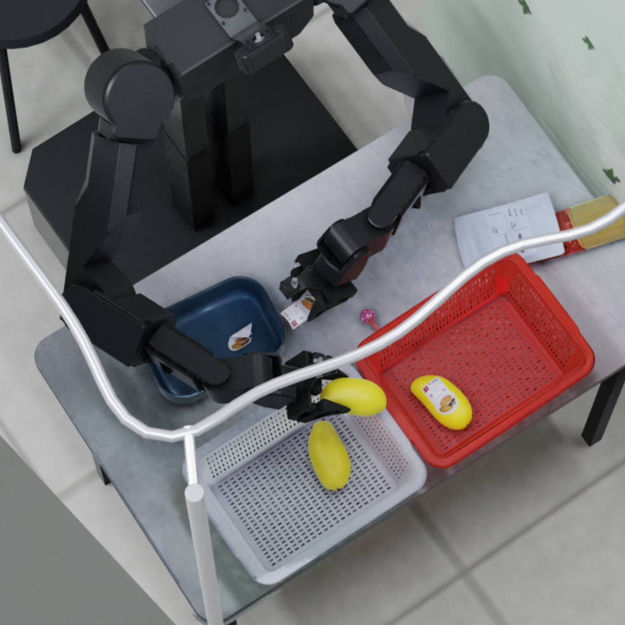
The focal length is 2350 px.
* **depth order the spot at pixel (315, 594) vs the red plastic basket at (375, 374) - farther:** the spot at pixel (315, 594)
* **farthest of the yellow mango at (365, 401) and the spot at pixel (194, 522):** the yellow mango at (365, 401)
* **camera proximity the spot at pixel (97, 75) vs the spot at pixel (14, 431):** the spot at pixel (97, 75)
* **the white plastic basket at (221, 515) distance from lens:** 391 centimetres
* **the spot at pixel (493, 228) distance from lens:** 419 centimetres
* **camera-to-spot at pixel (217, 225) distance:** 474 centimetres
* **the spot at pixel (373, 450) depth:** 406 centimetres
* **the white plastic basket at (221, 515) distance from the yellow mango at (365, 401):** 31 centimetres
